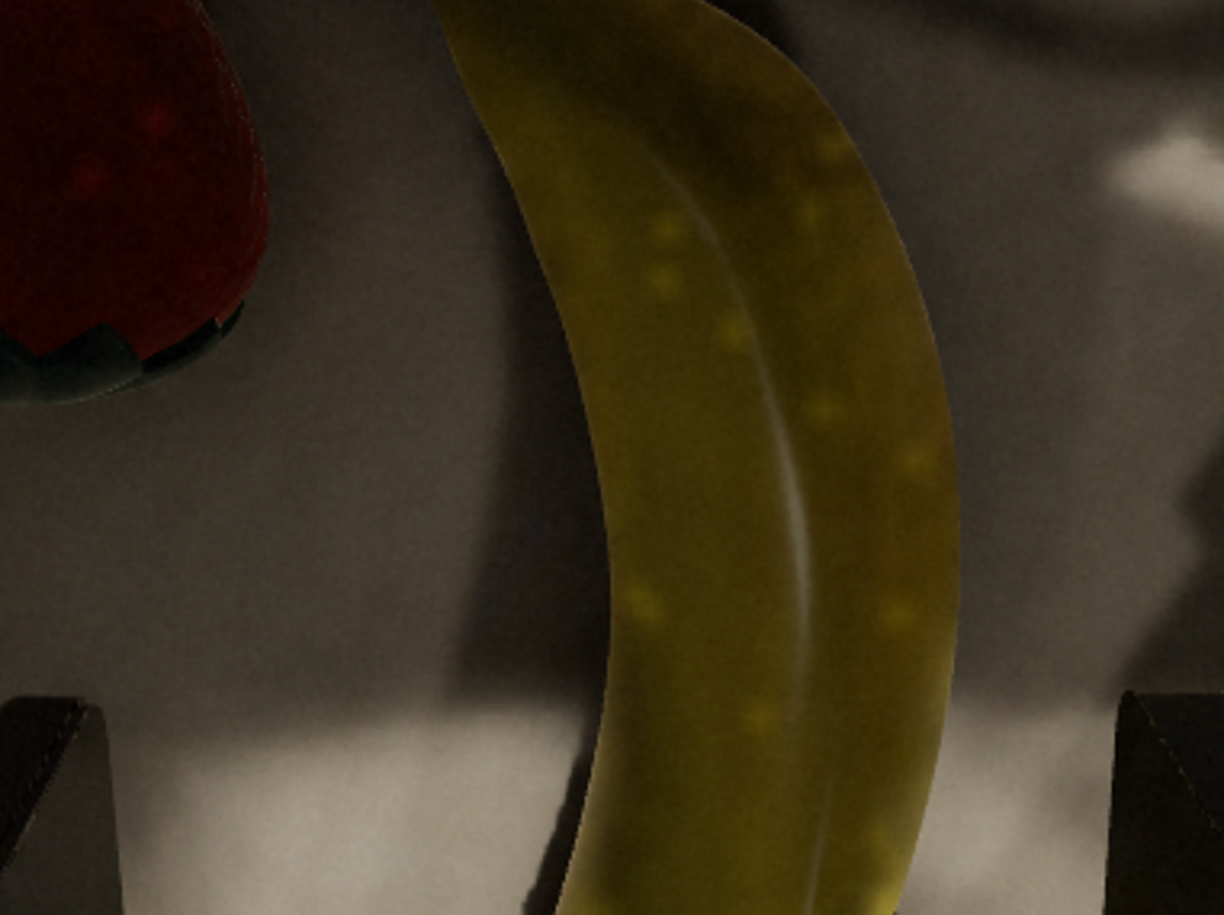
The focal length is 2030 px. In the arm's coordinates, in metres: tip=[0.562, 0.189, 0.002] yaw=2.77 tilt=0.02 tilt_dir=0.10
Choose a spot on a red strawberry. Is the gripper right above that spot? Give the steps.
Red strawberry: pixel (107, 139)
Where the gripper would land: (614, 472)
Offset right in the picture ~ -0.046 m
Offset up in the picture ~ 0.035 m
Picture right, in the arm's axes = (cos(yaw), sin(yaw)) = (cos(2.77), sin(2.77)) = (-0.932, 0.363)
Picture up, in the arm's axes = (-sin(yaw), cos(yaw)) = (-0.363, -0.932)
Move = offset right * picture right + offset up * picture up = -0.046 * (-0.932, 0.363) + 0.035 * (-0.363, -0.932) = (0.030, -0.049) m
New position = tip + move = (0.562, 0.189) + (0.030, -0.049) = (0.592, 0.140) m
Length of the move = sqrt(0.030**2 + (-0.049)**2) = 0.057 m
Lined up (within 0.02 m)? 0.057 >= 0.02, so no
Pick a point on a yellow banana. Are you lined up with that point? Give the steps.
Yellow banana: pixel (759, 290)
Where the gripper would land: (614, 472)
Offset right in the picture ~ 0.013 m
Offset up in the picture ~ 0.020 m
Picture right, in the arm's axes = (cos(yaw), sin(yaw)) = (cos(2.77), sin(2.77)) = (-0.932, 0.363)
Picture up, in the arm's axes = (-sin(yaw), cos(yaw)) = (-0.363, -0.932)
Move = offset right * picture right + offset up * picture up = 0.013 * (-0.932, 0.363) + 0.020 * (-0.363, -0.932) = (-0.019, -0.014) m
New position = tip + move = (0.562, 0.189) + (-0.019, -0.014) = (0.543, 0.175) m
Length of the move = sqrt((-0.019)**2 + (-0.014)**2) = 0.024 m
Lined up (within 0.02 m)? 0.024 >= 0.02, so no
